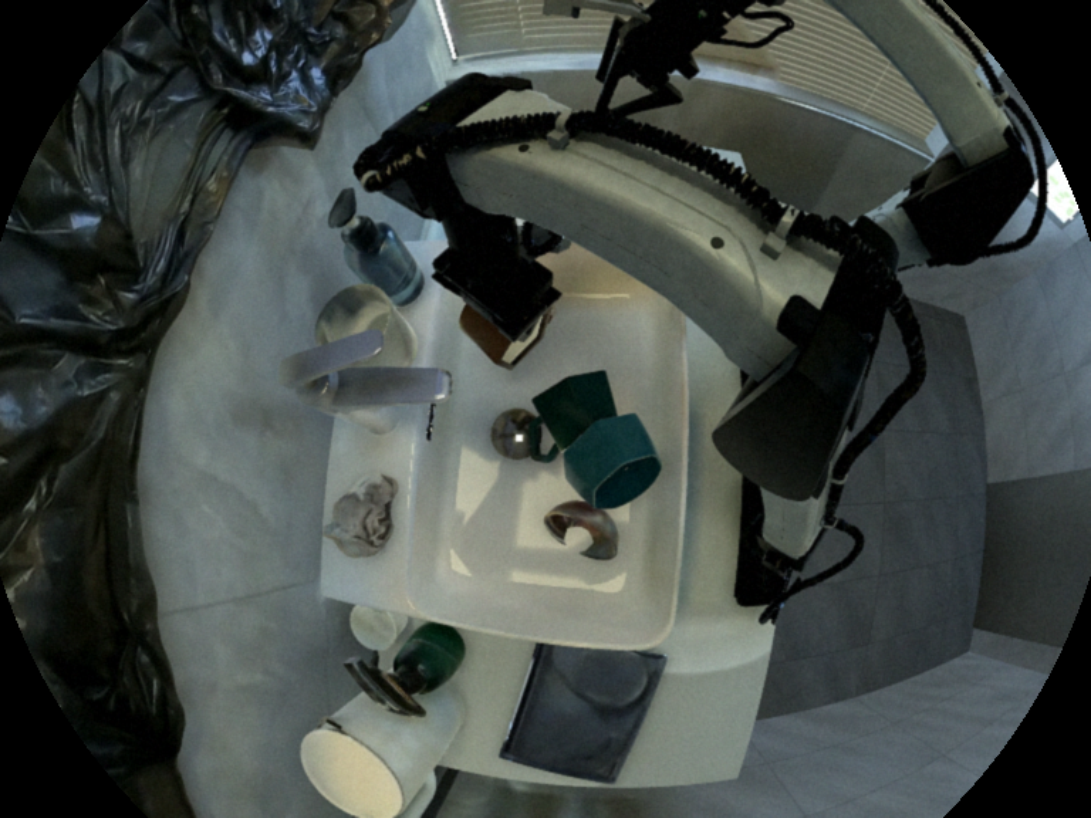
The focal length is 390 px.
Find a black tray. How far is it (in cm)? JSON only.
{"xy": [560, 703], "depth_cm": 44.7}
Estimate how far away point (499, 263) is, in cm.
29.8
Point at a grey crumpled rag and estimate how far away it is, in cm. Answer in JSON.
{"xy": [358, 529], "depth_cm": 38.2}
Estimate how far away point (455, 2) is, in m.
0.456
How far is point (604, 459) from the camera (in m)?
0.390
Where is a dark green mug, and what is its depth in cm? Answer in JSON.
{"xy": [563, 399], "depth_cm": 43.4}
